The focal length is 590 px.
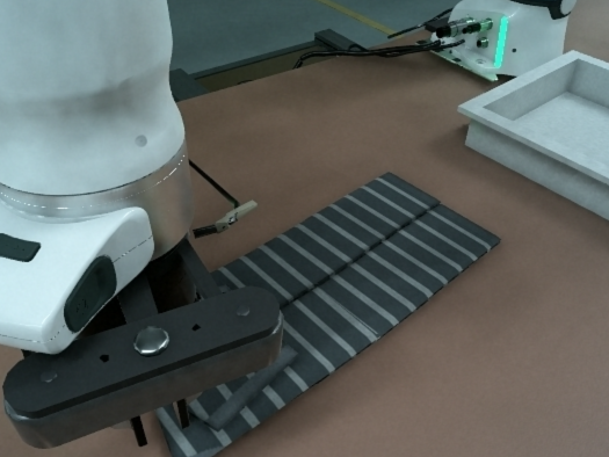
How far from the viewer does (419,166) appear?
2.481 ft

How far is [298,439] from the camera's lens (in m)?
0.461

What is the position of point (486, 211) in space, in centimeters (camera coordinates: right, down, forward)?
(21.4, -2.0, 68.7)

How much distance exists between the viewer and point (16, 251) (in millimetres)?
236

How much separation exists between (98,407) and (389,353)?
0.330 metres

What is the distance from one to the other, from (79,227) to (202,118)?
2.023 ft

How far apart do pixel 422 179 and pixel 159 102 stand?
1.742ft

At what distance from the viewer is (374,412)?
481mm

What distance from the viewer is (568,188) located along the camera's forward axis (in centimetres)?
70.1

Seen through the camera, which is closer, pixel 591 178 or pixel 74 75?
pixel 74 75

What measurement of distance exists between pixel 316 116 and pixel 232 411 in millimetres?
498

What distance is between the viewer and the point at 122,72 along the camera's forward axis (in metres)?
0.218

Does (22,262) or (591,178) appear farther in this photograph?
(591,178)

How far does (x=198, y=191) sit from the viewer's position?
706 millimetres

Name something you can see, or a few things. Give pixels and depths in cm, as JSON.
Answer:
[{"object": "tub", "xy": [597, 146], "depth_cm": 79.2}]

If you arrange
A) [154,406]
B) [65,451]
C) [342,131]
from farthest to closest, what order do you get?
[342,131]
[65,451]
[154,406]

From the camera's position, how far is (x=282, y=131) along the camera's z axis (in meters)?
0.815

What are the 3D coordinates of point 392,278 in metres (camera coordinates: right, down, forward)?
(0.089, 0.051, 0.586)
